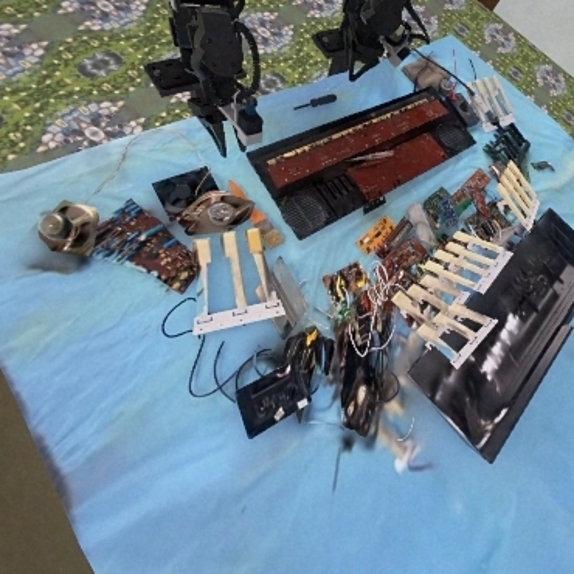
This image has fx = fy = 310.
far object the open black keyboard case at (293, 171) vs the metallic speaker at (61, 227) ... The open black keyboard case.
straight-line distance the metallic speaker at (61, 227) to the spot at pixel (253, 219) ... 30.9 cm.
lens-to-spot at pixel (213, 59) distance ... 42.8 cm.
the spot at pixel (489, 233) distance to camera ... 72.7 cm.
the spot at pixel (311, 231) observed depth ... 68.5 cm.
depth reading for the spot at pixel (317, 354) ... 61.0 cm.
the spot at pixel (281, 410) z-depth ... 55.9 cm.
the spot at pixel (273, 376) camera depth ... 57.0 cm.
